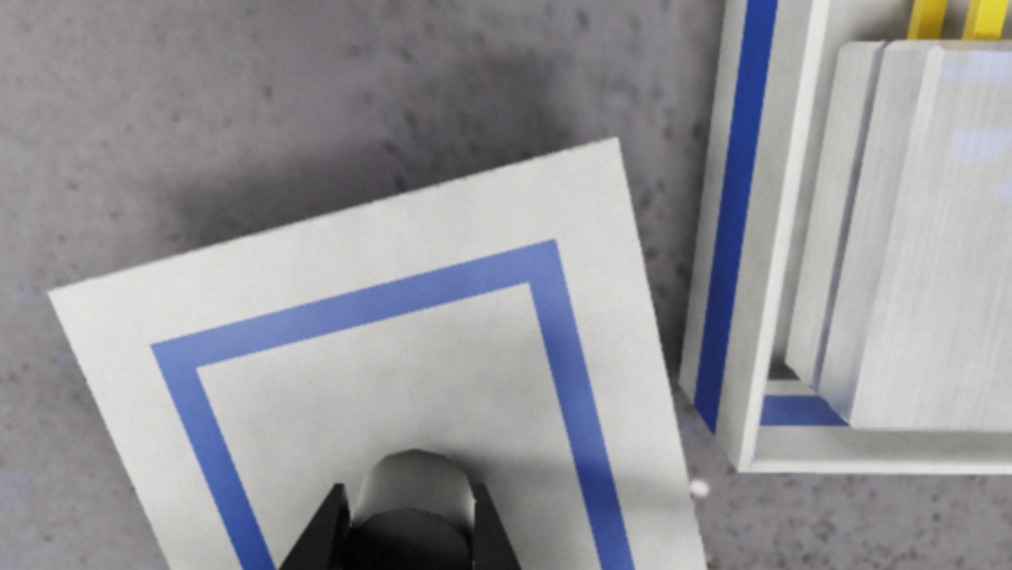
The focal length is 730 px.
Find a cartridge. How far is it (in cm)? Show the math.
Position in the image: (863, 83)
Edge pixels: (796, 373), (866, 41)
Span in the image = √((866 - 796)² + (373 - 41)²) = 339 px
Real span ≈ 6.8 cm
Distance from the camera = focal length × real span / span in the image = 730 × 6.8 / 339 = 14.6 cm
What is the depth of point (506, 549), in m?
0.106
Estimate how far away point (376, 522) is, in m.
0.111
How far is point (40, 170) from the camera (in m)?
0.155
